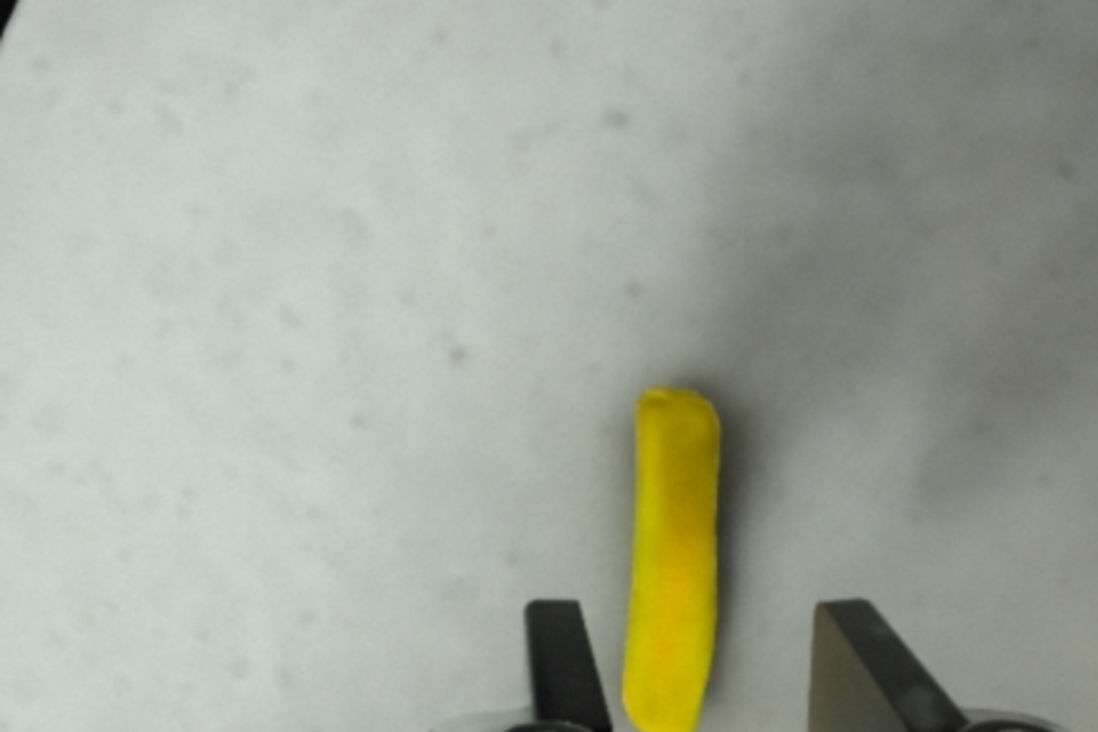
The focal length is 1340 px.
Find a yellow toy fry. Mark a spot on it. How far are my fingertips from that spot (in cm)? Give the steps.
Where the fingertips would meet: at (691, 667), depth ≈ 17.1 cm
Yellow toy fry: at (662, 568), depth ≈ 20.4 cm
Ahead = object depth - fingertip depth = 20.4 - 17.1 = 3.3 cm
Right of the fingertips ≈ 0.1 cm
Down from the fingertips ≈ -1.0 cm
Distance = √(ahead² + right² + down²) = √(3.3² + 0.1² + (-1.0)²) = 3.4 cm
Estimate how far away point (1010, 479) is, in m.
0.206
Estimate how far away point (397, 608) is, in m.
0.212
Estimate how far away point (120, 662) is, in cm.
21.5
